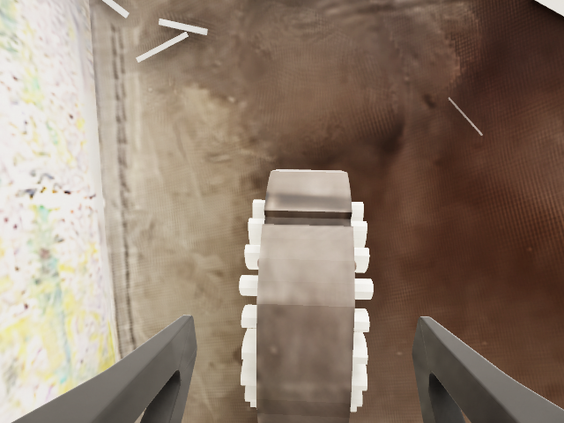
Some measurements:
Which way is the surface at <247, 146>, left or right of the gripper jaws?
left
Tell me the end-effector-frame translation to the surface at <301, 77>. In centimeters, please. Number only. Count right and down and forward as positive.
(-0.4, -5.6, 11.7)
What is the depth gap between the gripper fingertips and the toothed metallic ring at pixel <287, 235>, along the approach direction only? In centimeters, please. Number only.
1.2
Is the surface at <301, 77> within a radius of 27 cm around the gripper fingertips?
yes
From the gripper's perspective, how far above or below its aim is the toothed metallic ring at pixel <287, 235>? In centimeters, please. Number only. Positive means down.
-2.5
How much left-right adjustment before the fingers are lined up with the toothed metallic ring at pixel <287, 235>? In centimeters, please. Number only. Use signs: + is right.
-0.5
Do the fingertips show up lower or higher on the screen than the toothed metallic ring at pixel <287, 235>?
lower
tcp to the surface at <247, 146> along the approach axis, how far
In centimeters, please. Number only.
10.6
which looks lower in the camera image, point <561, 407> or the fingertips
point <561, 407>
